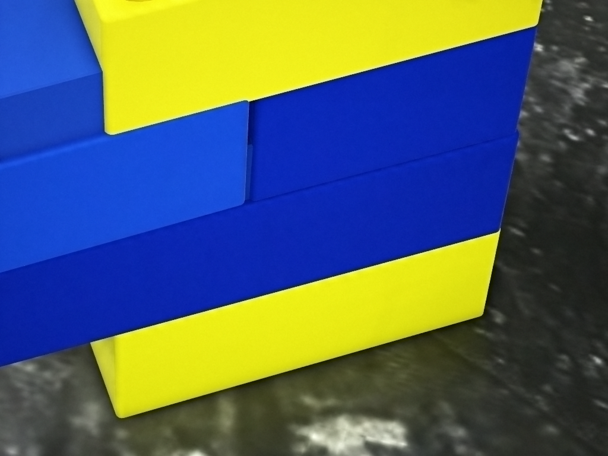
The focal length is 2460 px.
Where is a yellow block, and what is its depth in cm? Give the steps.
Position in the image: (266, 331)
Endpoints: (103, 381), (491, 273)
Size in pixels = √((491 - 103)² + (381 - 273)²) = 403 px
Physical size ≈ 9.7 cm
Distance from the camera = focal length · physical size / size in pixels = 2460 · 9.7 / 403 = 59.2 cm
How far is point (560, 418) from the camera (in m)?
0.59
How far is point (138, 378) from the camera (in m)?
0.58
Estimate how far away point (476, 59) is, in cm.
51.9
